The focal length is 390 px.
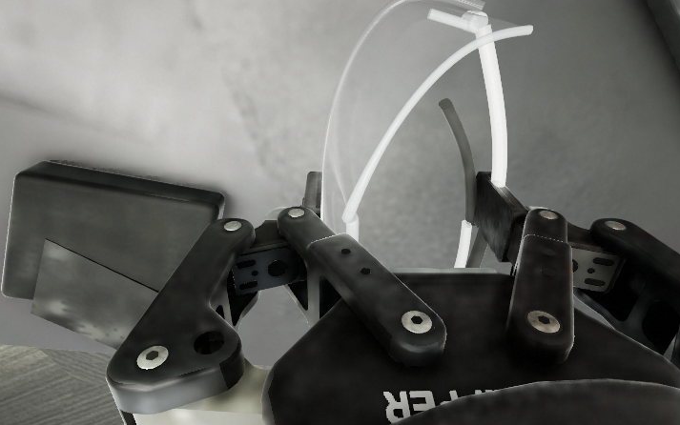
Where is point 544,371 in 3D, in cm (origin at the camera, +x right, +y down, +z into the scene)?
(3.9, 3.0, 7.3)

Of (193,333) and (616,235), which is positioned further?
(616,235)

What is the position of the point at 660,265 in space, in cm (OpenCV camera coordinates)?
(8.4, 1.4, 9.9)

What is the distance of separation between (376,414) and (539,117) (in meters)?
0.234

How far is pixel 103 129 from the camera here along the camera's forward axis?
242 mm

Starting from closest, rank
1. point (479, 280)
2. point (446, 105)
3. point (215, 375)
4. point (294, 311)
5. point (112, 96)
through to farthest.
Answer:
1. point (215, 375)
2. point (479, 280)
3. point (446, 105)
4. point (112, 96)
5. point (294, 311)

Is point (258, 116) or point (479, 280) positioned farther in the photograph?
point (258, 116)

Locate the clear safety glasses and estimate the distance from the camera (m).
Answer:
(422, 50), 0.108 m

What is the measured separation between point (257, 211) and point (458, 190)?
14.0 cm

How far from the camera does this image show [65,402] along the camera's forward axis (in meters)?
1.598

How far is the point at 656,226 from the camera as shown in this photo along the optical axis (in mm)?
283

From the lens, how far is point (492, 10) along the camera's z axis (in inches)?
8.35

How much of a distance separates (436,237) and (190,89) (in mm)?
192

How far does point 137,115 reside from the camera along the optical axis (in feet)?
0.781

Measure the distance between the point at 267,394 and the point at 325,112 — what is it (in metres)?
0.193

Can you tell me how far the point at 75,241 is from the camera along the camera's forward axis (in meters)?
0.252

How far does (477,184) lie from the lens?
0.162 metres

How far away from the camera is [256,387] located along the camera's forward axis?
0.076 m
